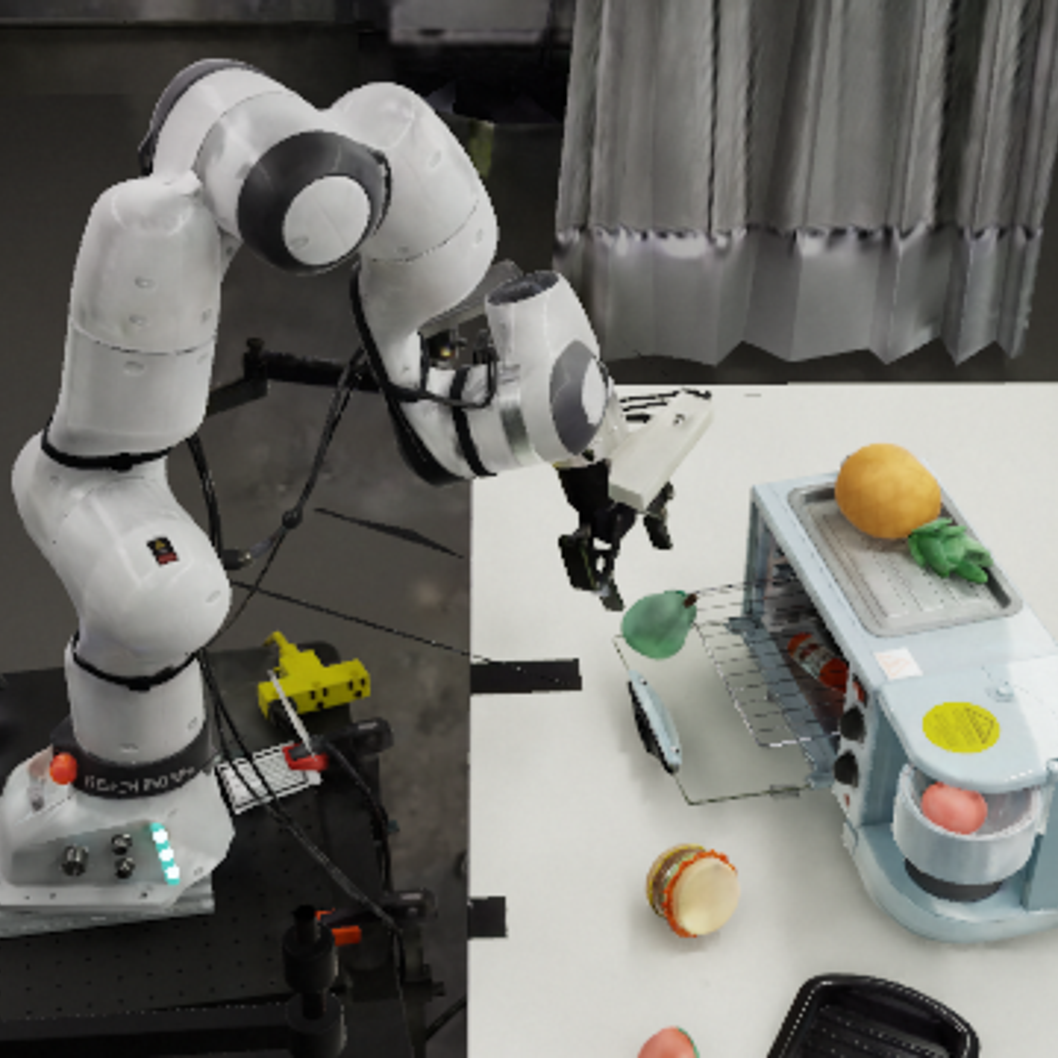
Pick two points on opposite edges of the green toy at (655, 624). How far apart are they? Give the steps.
Actual span ≈ 7.2 cm
Edges: (642, 655), (671, 590)
Apparent span = √((671 - 642)² + (655 - 590)²) = 71 px
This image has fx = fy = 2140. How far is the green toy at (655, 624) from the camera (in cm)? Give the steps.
Depth = focal length · actual span / apparent span = 2140 · 7.2 / 71 = 217.0 cm
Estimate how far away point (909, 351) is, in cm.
390.4
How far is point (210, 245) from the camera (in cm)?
155.6
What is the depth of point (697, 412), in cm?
196.3
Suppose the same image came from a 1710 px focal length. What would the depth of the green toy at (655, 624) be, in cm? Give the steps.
Depth = focal length · actual span / apparent span = 1710 · 7.2 / 71 = 173.4 cm
